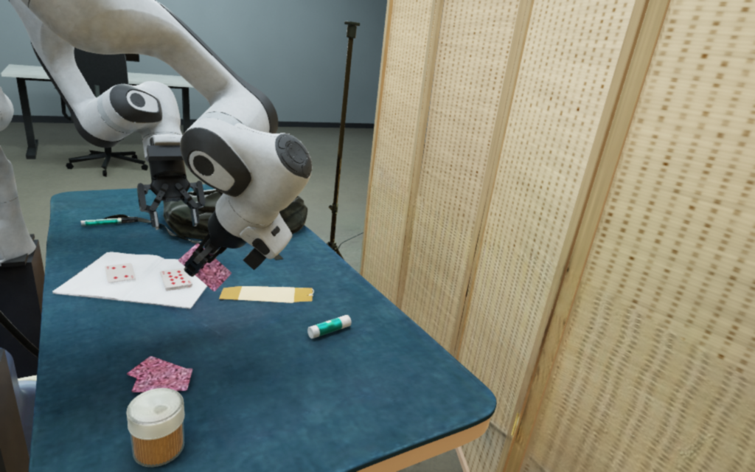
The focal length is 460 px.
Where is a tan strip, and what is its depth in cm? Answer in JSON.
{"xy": [258, 291], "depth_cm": 110.5}
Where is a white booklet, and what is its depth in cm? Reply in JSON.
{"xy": [150, 287], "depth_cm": 106.5}
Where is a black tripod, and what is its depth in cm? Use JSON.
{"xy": [352, 27], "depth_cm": 193.0}
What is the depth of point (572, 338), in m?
1.07
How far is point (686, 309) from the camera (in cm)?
89.3
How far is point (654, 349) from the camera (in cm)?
94.9
